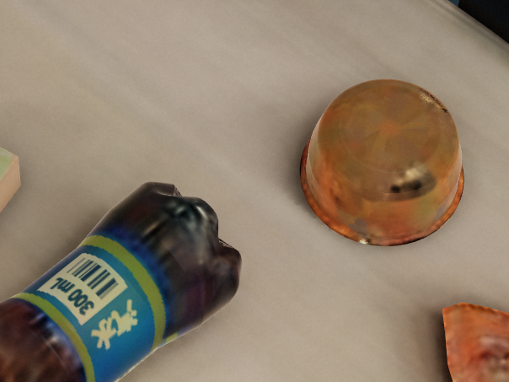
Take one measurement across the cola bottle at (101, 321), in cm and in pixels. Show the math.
Physical size ≈ 5.8 cm
Endpoints: (55, 264), (136, 365)
Apparent size = sqrt((136 - 55)^2 + (365 - 264)^2) = 129 px
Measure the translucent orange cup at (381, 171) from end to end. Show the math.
Physical size ≈ 7.9 cm
Endpoints: (381, 79), (381, 246)
Apparent size = 246 - 79 = 167 px
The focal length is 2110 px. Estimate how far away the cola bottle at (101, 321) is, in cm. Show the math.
Depth = focal length * physical size / apparent size = 2110 * 5.8 / 129 = 94.9 cm
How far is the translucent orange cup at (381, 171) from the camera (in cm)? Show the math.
Depth = focal length * physical size / apparent size = 2110 * 7.9 / 167 = 99.8 cm
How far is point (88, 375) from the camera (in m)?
0.917
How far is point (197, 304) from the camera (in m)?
0.937
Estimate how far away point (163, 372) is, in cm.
97.0
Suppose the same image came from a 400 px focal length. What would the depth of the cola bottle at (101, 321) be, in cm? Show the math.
Depth = focal length * physical size / apparent size = 400 * 5.8 / 129 = 18.0 cm
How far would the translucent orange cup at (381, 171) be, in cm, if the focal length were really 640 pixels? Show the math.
Depth = focal length * physical size / apparent size = 640 * 7.9 / 167 = 30.3 cm
